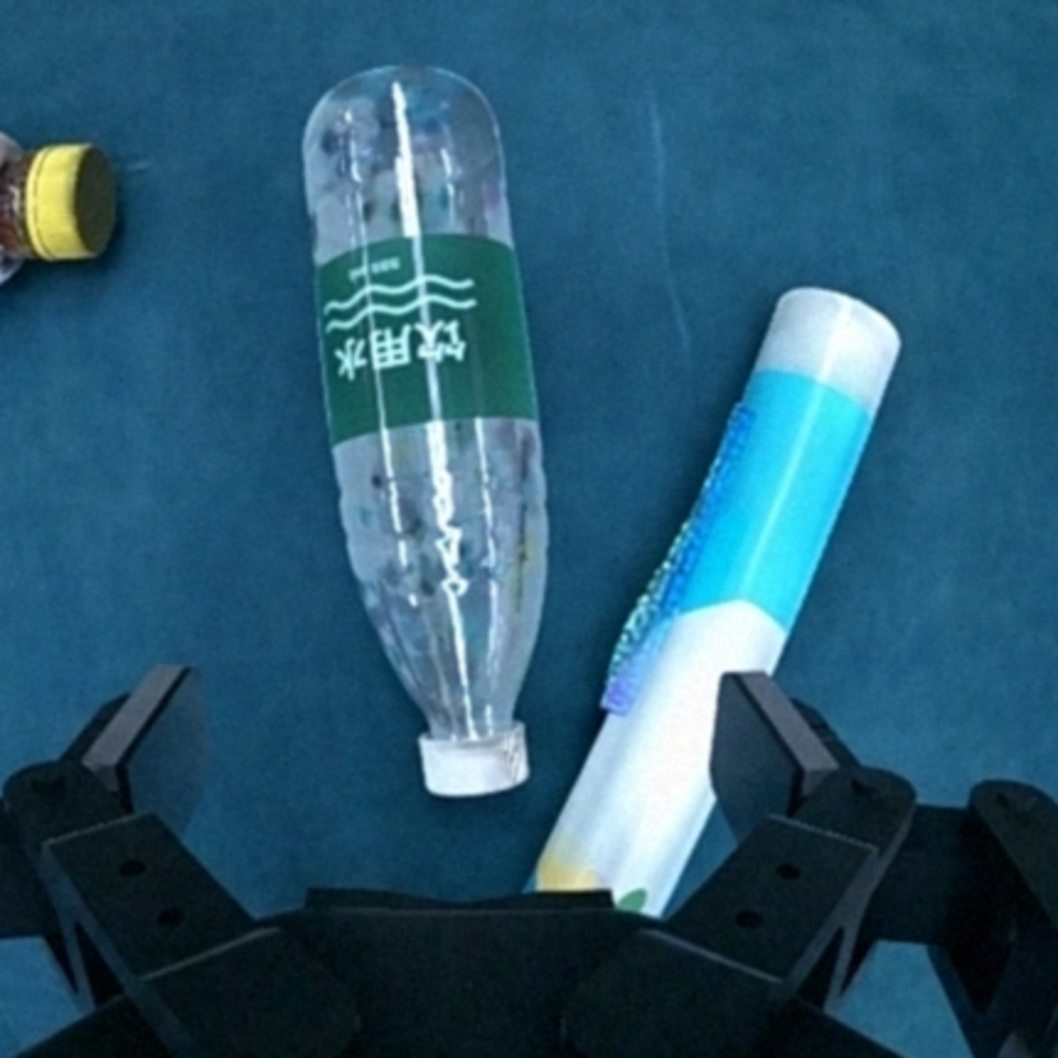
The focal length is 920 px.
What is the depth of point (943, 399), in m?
0.325
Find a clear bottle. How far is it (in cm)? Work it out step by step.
Pixel: (473, 606)
Opposite edges: (327, 414), (536, 391)
Span in the image = √((536 − 327)² + (414 − 391)²) = 210 px
True span ≈ 6.2 cm
Depth = focal length × true span ÷ span in the image = 920 × 6.2 ÷ 210 = 27.2 cm
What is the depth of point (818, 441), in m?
0.276
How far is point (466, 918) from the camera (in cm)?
8.3
